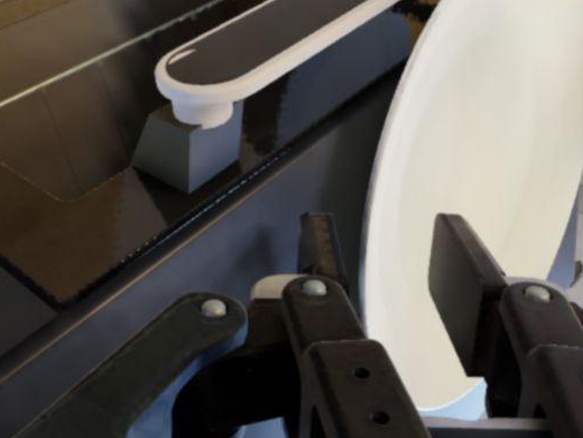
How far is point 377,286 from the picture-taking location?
0.676ft

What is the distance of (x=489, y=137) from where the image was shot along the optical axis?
254 millimetres

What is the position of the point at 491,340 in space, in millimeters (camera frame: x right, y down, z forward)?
(38, 23, 134)

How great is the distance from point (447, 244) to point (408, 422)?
0.08m

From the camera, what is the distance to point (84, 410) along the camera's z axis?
9.4 centimetres

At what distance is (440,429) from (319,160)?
10.0cm

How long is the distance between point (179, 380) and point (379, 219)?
10.5 cm

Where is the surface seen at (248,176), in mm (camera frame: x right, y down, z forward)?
(-11, -11, 171)

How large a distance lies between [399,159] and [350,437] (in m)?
0.13

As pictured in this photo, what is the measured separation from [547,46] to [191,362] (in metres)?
0.22

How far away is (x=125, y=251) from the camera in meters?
0.15

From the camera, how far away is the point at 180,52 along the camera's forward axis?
6.01 inches

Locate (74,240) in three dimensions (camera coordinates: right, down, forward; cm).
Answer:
(-5.0, 0.5, 15.3)

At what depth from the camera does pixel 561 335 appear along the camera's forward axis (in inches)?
4.54

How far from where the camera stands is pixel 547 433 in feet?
0.32

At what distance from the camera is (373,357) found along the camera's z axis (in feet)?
0.33

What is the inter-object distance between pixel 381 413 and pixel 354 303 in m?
0.13

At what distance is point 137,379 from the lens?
3.96 inches
